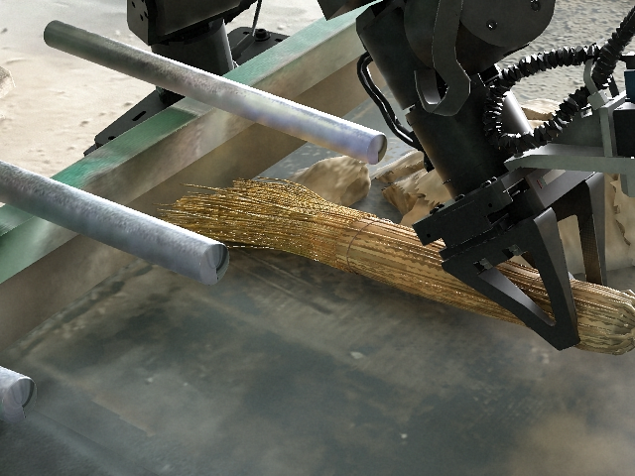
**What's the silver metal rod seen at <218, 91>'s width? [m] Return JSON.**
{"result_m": 0.020}

